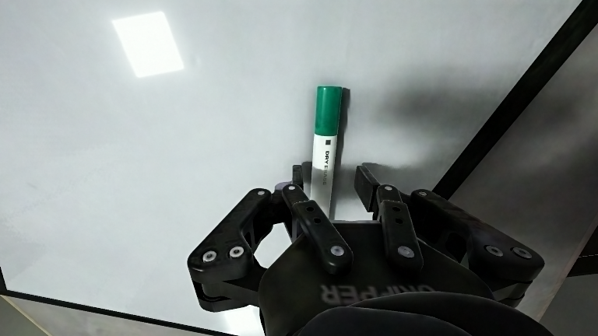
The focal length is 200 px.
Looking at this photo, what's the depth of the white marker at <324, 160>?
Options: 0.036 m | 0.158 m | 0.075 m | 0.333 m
0.158 m

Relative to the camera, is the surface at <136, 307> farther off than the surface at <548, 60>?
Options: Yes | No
Yes

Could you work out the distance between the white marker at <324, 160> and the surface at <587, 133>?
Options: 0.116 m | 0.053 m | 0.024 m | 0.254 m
0.254 m

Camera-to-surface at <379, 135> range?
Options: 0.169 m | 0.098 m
0.169 m

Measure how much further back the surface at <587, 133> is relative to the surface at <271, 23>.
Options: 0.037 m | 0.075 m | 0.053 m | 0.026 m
0.053 m

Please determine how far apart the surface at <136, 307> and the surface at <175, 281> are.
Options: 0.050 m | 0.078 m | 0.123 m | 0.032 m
0.078 m

